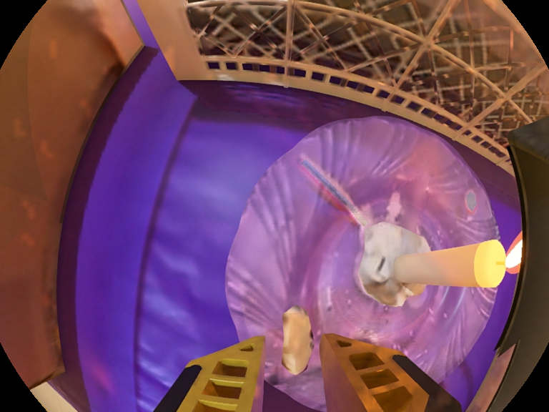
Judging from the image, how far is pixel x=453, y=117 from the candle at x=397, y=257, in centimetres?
about 11.8 cm
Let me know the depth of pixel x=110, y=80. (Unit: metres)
about 0.137 m
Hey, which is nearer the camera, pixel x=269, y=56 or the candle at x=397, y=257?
the candle at x=397, y=257
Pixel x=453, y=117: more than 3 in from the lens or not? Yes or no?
yes
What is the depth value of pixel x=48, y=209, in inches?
about 4.1 in
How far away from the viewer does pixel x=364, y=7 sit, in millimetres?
about 73 mm
